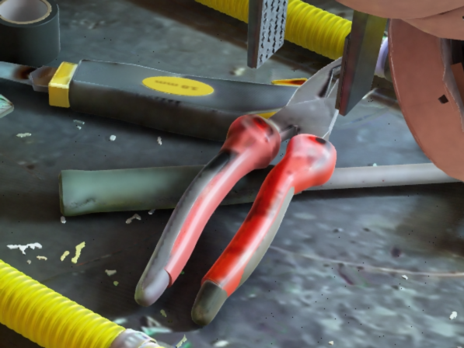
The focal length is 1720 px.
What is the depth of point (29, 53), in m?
0.981
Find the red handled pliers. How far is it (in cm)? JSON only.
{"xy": [310, 116], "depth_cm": 89.3}
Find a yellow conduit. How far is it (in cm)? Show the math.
Location: (88, 341)
Edge pixels: (36, 342), (62, 295)
Span in pixels = sqrt((62 - 36)**2 + (342 - 295)**2) = 54 px
Physical span ~ 2.4 cm
Depth = focal length * physical span / span in pixels = 1720 * 2.4 / 54 = 76.4 cm
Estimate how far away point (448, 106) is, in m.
0.489
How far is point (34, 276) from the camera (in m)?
0.840
